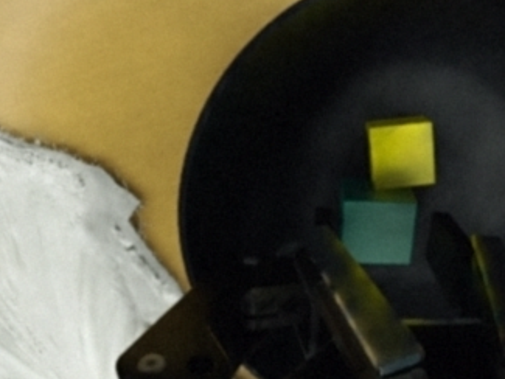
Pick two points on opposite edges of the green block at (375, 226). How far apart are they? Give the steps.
Actual size ≈ 3.0 cm
Endpoints: (371, 263), (380, 189)
Apparent size = sqrt((380 - 371)^2 + (263 - 189)^2) = 75 px
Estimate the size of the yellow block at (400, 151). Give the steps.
Actual size ≈ 2.8 cm
Endpoints: (398, 118), (404, 186)
Apparent size = sqrt((404 - 398)^2 + (186 - 118)^2) = 68 px
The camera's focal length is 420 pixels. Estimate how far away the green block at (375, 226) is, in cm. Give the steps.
Distance = focal length * actual size / apparent size = 420 * 3.0 / 75 = 16.8 cm
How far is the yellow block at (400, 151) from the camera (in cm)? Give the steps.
Distance = focal length * actual size / apparent size = 420 * 2.8 / 68 = 17.3 cm
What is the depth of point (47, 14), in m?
0.169
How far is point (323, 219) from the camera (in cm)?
15.3
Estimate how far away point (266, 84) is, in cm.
13.9
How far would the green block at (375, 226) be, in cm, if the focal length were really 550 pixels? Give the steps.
Distance = focal length * actual size / apparent size = 550 * 3.0 / 75 = 22.0 cm
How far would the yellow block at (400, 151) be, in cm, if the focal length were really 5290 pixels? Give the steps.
Distance = focal length * actual size / apparent size = 5290 * 2.8 / 68 = 217.8 cm
